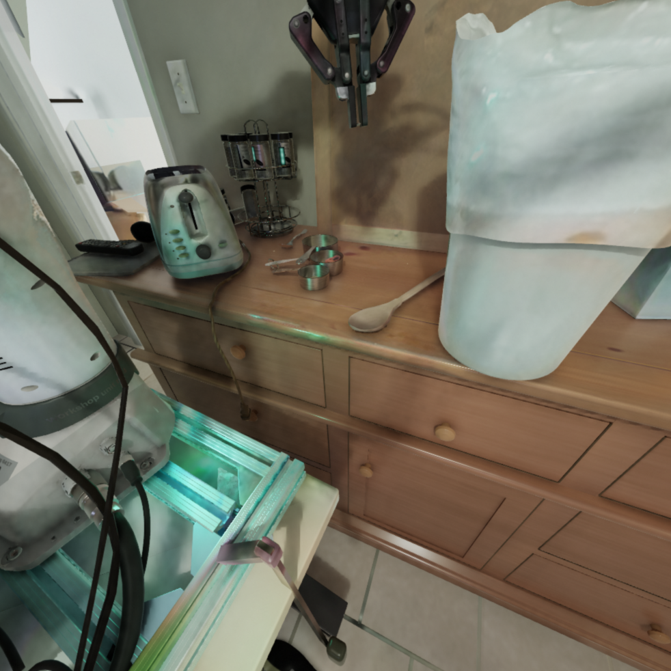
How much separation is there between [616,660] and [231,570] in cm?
111.9

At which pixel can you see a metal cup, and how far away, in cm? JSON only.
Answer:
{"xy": [308, 247], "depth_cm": 64.7}

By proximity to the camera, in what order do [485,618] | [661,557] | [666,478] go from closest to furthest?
1. [666,478]
2. [661,557]
3. [485,618]

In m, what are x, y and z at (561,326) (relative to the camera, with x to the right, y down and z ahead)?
(0.233, -0.009, 0.295)

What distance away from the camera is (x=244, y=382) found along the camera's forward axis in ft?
2.42

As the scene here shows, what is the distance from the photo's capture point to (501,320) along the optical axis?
1.022 feet

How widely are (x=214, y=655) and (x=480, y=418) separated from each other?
45.8 cm

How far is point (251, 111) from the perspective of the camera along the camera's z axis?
780 mm

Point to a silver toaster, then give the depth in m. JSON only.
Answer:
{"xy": [183, 194], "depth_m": 0.489}

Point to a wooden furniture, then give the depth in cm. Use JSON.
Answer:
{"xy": [460, 408], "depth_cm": 50.5}

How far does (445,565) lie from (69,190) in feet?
6.92

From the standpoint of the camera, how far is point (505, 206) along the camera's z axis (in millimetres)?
254

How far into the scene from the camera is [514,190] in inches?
9.58

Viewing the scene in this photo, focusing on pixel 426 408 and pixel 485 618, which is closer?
pixel 426 408

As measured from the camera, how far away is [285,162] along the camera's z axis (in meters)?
0.71

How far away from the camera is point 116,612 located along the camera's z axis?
269 mm

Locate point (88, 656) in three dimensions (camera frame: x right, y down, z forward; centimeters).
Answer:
(-19.7, 25.7, 23.1)

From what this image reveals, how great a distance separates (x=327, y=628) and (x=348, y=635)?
0.469 ft

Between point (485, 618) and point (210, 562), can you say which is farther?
point (485, 618)

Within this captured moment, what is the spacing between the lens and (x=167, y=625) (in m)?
0.26
